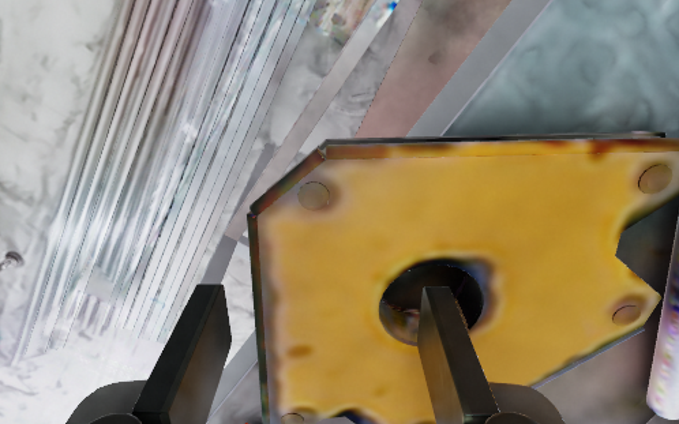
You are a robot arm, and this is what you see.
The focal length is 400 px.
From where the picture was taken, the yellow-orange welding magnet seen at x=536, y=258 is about 0.102m away.
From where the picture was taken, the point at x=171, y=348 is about 0.085m away.
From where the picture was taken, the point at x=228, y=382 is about 0.160m away.
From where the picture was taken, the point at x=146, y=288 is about 1.171m away.
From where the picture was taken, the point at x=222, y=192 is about 1.029m away.
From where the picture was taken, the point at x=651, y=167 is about 0.091m away.
